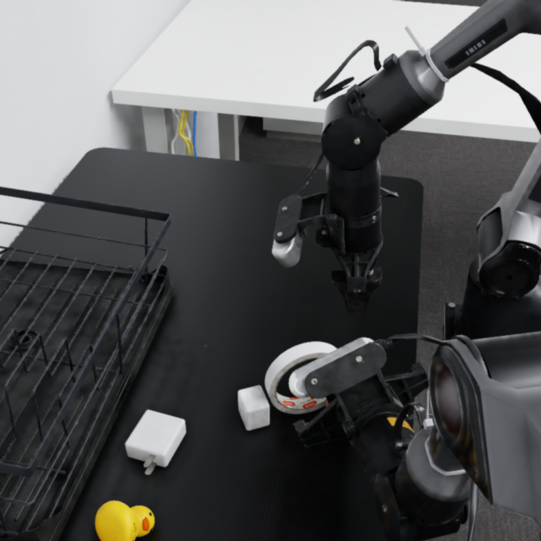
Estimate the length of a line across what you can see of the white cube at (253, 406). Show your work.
True size ≈ 4.5 cm
Opposite edges: (248, 387), (259, 427)
Size in the image = sqrt((259 - 248)^2 + (427 - 387)^2) = 41 px
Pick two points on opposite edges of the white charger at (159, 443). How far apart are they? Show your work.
True size ≈ 5.0 cm
Opposite edges: (135, 428), (174, 453)
Size in the image = sqrt((174 - 135)^2 + (453 - 428)^2) = 46 px
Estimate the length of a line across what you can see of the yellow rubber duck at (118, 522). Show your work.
True size ≈ 5.5 cm
Opposite edges: (95, 522), (154, 522)
Size in the image = 154 - 95 = 59 px
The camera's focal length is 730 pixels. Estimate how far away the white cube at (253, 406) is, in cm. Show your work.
Distance = focal length * true size / size in the image = 730 * 4.5 / 41 = 80.1 cm
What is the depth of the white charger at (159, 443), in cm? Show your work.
Distance = focal length * true size / size in the image = 730 * 5.0 / 46 = 79.3 cm
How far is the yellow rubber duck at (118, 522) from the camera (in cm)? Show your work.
Distance = focal length * true size / size in the image = 730 * 5.5 / 59 = 68.1 cm
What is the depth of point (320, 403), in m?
0.830
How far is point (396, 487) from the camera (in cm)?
56.9
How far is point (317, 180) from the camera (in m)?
1.243
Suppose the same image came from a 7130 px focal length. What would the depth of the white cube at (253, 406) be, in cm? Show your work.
Distance = focal length * true size / size in the image = 7130 * 4.5 / 41 = 782.6 cm
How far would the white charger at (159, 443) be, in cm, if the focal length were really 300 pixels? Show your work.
Distance = focal length * true size / size in the image = 300 * 5.0 / 46 = 32.6 cm
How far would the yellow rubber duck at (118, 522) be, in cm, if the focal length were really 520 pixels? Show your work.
Distance = focal length * true size / size in the image = 520 * 5.5 / 59 = 48.5 cm
